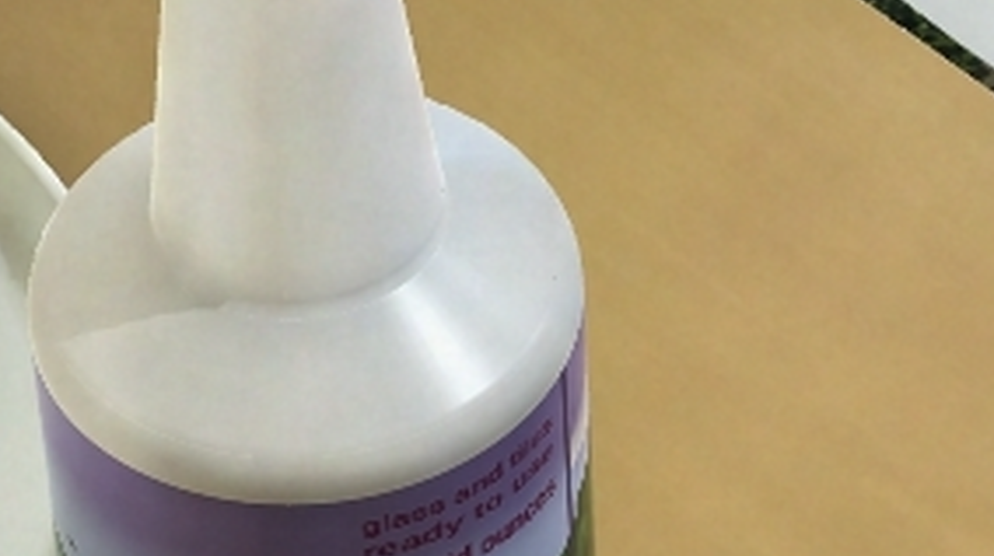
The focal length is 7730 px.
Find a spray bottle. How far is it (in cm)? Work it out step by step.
Location: (316, 484)
Edges: (49, 485), (591, 458)
Size in pixels = √((591 − 49)² + (485 − 458)²) = 543 px
Actual size ≈ 8.7 cm
Distance from the camera = focal length × actual size ÷ size in pixels = 7730 × 8.7 ÷ 543 = 123.9 cm
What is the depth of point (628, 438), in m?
1.405
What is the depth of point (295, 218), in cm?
119.2
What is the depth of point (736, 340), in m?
1.422
